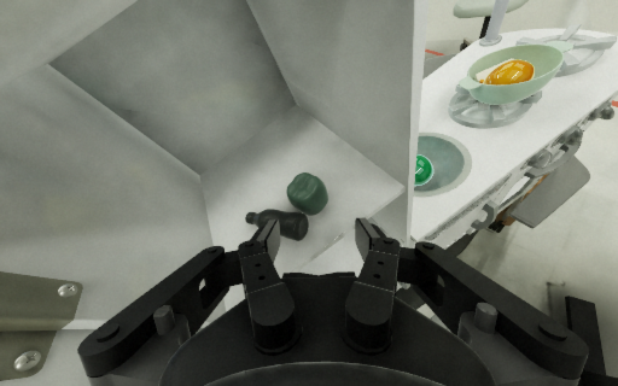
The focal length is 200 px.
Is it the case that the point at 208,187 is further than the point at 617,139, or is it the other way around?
the point at 617,139

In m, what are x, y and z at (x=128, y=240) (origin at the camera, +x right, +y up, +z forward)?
(-0.155, -0.041, 0.169)

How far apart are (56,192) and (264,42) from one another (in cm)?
30.6

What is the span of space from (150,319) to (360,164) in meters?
0.234

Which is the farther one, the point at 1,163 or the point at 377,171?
the point at 377,171

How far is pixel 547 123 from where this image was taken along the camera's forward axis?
0.343m

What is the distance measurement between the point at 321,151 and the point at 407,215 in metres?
0.148

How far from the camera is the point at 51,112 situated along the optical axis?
184mm

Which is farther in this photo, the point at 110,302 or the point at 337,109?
the point at 337,109

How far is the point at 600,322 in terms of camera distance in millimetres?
749

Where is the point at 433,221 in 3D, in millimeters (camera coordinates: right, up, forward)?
(210, -48, 328)

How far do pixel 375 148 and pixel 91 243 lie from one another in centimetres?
25.8

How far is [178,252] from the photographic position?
208mm

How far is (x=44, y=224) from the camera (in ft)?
0.412

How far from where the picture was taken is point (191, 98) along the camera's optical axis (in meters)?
0.303

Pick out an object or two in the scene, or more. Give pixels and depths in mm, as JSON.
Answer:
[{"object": "dark bottle", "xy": [296, 227], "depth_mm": 202}, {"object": "light green bowl", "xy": [546, 56], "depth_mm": 337}, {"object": "orange teardrop-shaped toy", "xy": [514, 69], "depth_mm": 315}, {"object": "oven knob", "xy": [544, 157], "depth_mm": 354}, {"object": "dark green toy pepper", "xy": [301, 189], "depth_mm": 214}]

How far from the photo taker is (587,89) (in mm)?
348

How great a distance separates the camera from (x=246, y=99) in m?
0.341
